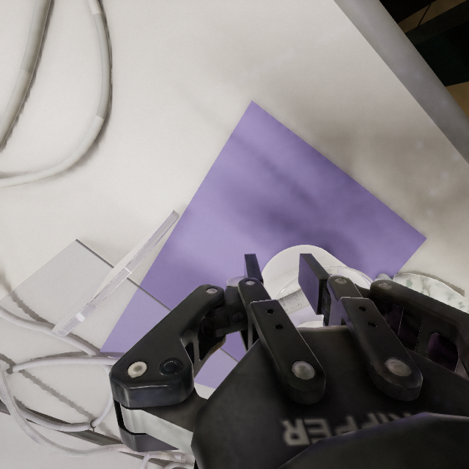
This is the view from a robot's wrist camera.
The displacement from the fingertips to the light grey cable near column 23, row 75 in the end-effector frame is 19.3 cm left, 12.9 cm up and 8.7 cm forward.
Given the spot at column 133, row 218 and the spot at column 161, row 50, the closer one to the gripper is the spot at column 133, row 218.
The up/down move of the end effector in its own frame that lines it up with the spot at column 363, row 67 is 14.7 cm up.
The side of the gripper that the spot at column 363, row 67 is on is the right.
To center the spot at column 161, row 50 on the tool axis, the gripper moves 8.6 cm left and 15.3 cm up.
